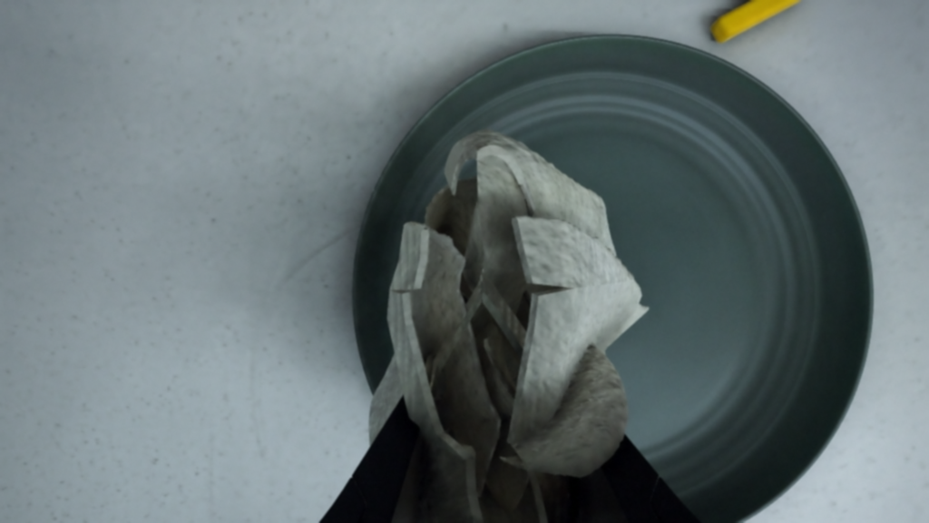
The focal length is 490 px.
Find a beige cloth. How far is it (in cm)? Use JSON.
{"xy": [506, 257], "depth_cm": 11.7}
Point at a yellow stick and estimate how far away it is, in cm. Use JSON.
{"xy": [733, 26], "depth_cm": 26.2}
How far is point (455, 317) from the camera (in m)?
0.118
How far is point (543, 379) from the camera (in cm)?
10.0
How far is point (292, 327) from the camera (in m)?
0.272
